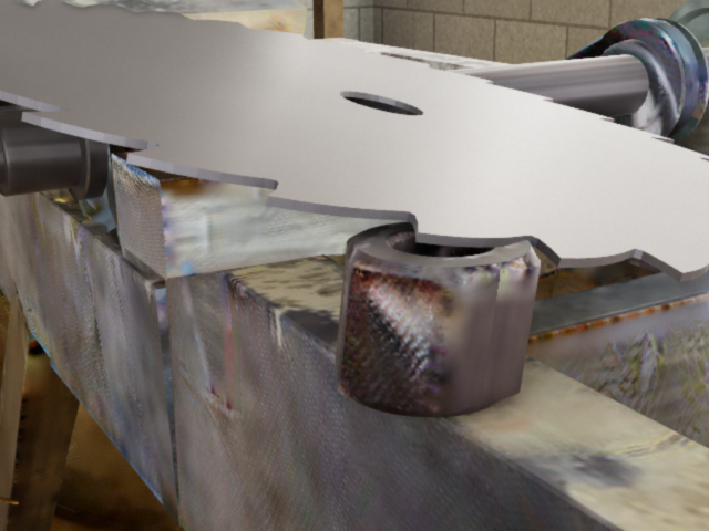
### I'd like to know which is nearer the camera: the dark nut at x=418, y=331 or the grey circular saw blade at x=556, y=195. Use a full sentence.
Weighing the dark nut at x=418, y=331 against the grey circular saw blade at x=556, y=195 for camera distance, the nearer is the dark nut.

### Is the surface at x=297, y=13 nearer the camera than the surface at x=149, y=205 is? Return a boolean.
False

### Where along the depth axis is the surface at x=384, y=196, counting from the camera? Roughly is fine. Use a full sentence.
The surface at x=384, y=196 sits 23 cm from the camera.

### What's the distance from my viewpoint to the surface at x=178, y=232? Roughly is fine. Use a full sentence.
Along the camera's viewing axis, the surface at x=178, y=232 is 31 cm out.

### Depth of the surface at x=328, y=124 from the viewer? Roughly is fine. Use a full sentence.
The surface at x=328, y=124 has a depth from the camera of 30 cm.

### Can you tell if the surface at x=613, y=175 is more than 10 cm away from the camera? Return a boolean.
True

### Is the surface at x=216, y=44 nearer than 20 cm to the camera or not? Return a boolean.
False

